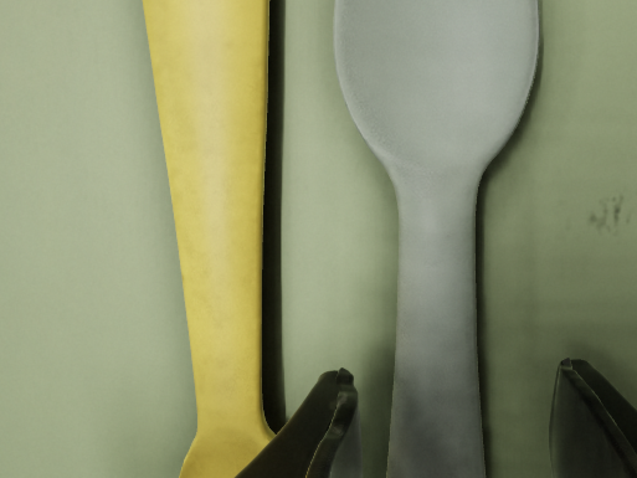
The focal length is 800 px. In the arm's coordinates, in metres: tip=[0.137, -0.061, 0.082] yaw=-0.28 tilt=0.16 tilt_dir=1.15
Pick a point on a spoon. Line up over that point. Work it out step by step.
Spoon: at (416, 82)
Spot straight below the gripper: (453, 383)
Gap right in the image ≈ -0.006 m
Gap up in the image ≈ 0.050 m
Image right, in the arm's axes = (cos(yaw), sin(yaw)) = (cos(-0.28), sin(-0.28)) = (0.961, -0.276)
Image up, in the arm's axes = (-sin(yaw), cos(yaw)) = (0.276, 0.961)
Move = gap right · image right + gap up · image up = -0.006 · (0.961, -0.276) + 0.050 · (0.276, 0.961) = (0.008, 0.050) m
New position = tip + move = (0.137, -0.061) + (0.008, 0.050) = (0.145, -0.011) m
Length of the move = √(0.008² + 0.050²) = 0.051 m
Lined up before moving (within 0.02 m)? 0.051 ≥ 0.02, so no
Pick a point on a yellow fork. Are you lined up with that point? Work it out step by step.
Yellow fork: at (210, 123)
Spot straight below the gripper: (453, 383)
Gap right in the image ≈ -0.039 m
Gap up in the image ≈ 0.044 m
Image right, in the arm's axes = (cos(yaw), sin(yaw)) = (cos(-0.28), sin(-0.28)) = (0.961, -0.276)
Image up, in the arm's axes = (-sin(yaw), cos(yaw)) = (0.276, 0.961)
Move = gap right · image right + gap up · image up = -0.039 · (0.961, -0.276) + 0.044 · (0.276, 0.961) = (-0.025, 0.053) m
New position = tip + move = (0.137, -0.061) + (-0.025, 0.053) = (0.112, -0.008) m
Length of the move = √((-0.025)² + 0.053²) = 0.059 m
Lined up (within 0.02 m)? 0.059 ≥ 0.02, so no
